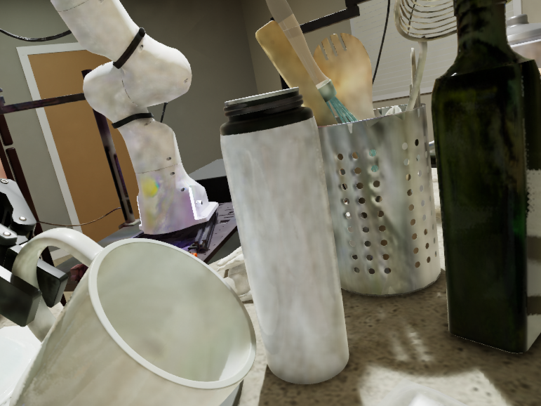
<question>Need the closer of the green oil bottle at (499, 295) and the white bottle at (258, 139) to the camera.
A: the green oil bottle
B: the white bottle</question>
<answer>B</answer>
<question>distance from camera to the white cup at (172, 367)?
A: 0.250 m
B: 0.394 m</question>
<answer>A</answer>
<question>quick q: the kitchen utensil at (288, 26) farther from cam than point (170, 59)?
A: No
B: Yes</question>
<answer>A</answer>
